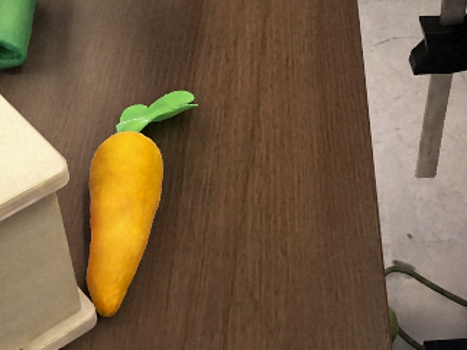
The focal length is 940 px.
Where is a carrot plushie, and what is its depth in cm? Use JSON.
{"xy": [130, 197], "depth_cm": 48.7}
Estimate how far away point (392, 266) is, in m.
1.354
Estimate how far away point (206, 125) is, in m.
0.569
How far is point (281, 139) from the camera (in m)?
0.553
